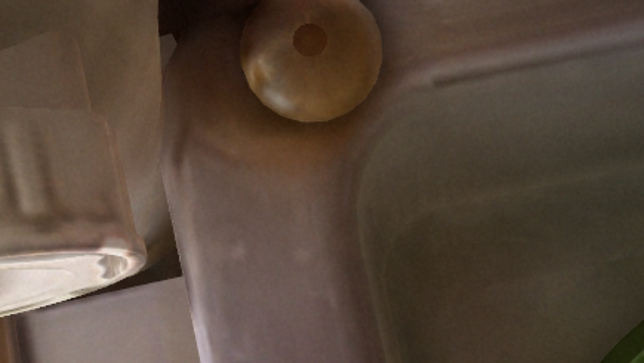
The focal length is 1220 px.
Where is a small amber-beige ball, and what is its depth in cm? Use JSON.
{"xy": [279, 43], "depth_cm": 28.4}
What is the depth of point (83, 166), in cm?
17.1
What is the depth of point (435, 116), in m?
0.31
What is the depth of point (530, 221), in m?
0.44
